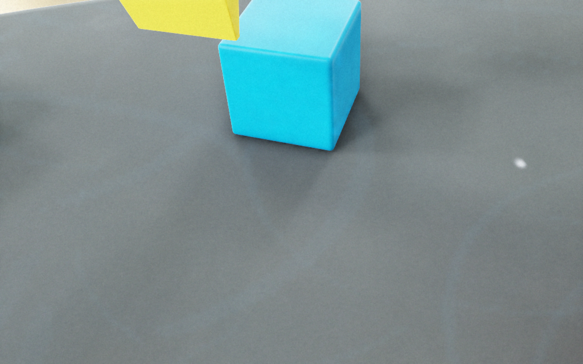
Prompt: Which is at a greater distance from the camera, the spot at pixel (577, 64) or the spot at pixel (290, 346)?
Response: spot at pixel (577, 64)

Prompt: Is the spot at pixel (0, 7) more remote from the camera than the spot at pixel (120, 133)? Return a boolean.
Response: true

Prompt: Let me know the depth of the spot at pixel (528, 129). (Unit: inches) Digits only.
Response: 6.6

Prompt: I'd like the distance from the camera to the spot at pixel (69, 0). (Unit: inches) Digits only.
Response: 72.6

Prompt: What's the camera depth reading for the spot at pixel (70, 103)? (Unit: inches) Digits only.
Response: 7.4

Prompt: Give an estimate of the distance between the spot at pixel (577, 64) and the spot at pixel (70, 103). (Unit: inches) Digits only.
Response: 6.2

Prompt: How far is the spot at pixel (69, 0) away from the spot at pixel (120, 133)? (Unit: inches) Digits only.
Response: 73.2

